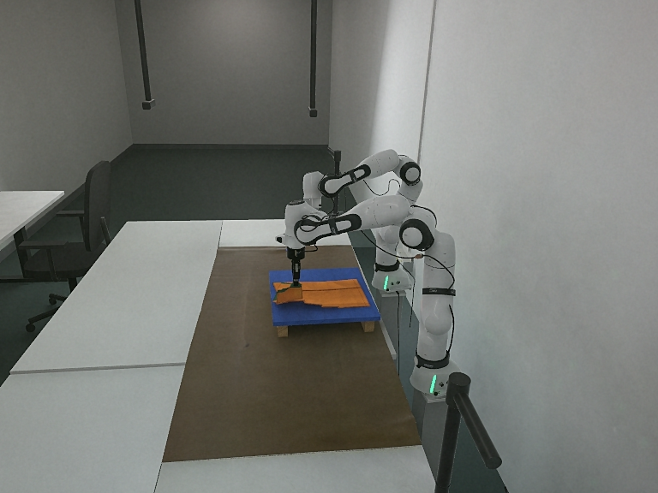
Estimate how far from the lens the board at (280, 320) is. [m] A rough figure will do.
2.0
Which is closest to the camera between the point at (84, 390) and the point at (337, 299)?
point at (84, 390)
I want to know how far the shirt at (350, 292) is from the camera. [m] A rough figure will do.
2.2
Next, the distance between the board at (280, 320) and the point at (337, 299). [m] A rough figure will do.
0.3
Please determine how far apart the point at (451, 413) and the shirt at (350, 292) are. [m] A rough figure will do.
1.2
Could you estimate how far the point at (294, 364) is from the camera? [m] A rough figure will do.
1.9
